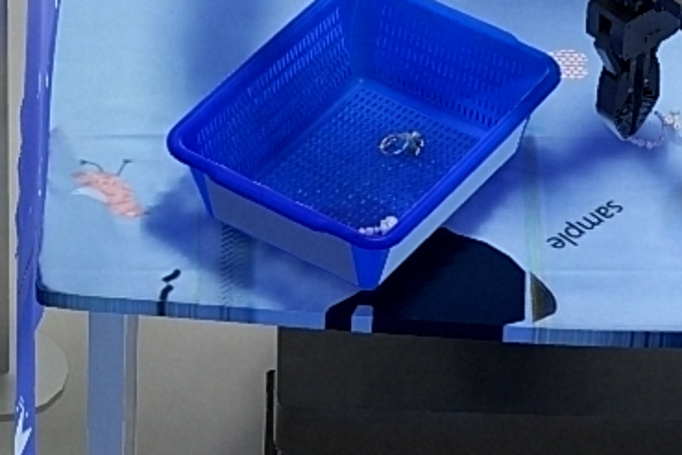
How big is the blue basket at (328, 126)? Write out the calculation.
Physical size: about 25.8 cm
Edges: (279, 30), (454, 210)
Size in the image = sqrt((454 - 279)^2 + (210 - 30)^2) = 251 px
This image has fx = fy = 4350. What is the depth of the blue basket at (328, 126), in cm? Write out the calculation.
Distance = focal length * physical size / size in the image = 4350 * 25.8 / 251 = 447.1 cm
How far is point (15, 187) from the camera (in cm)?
541.2
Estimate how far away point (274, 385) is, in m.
4.824
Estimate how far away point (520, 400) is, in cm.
473.6
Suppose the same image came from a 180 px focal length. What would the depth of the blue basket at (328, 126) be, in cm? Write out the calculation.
Distance = focal length * physical size / size in the image = 180 * 25.8 / 251 = 18.5 cm
